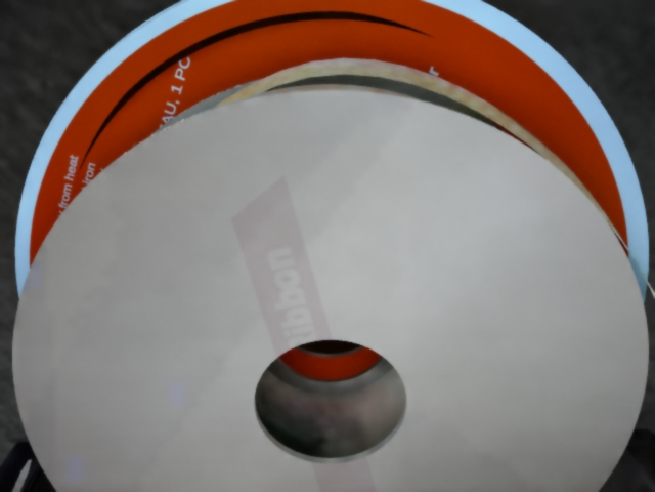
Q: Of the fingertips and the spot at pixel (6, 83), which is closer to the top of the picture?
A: The spot at pixel (6, 83).
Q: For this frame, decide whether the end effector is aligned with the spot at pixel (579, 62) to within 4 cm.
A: No.
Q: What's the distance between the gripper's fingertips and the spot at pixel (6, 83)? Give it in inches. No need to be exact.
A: Approximately 4 in.
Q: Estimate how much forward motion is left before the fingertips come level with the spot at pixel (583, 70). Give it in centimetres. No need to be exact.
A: Approximately 4 cm.
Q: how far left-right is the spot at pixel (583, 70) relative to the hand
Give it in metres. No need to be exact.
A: Right by 0.05 m.
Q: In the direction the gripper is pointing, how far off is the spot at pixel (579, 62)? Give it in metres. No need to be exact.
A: Approximately 0.04 m.
